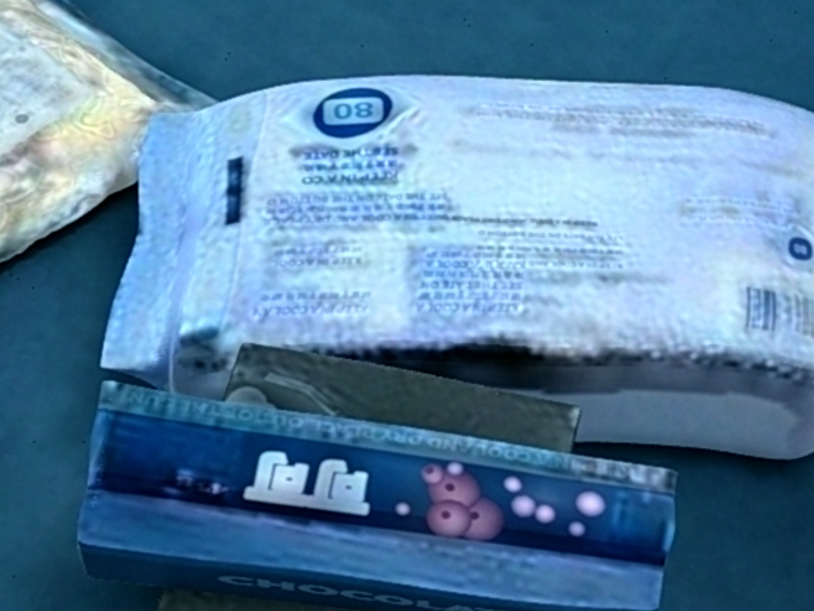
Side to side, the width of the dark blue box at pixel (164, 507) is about 53 millimetres.
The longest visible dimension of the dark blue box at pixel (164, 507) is 161 millimetres.
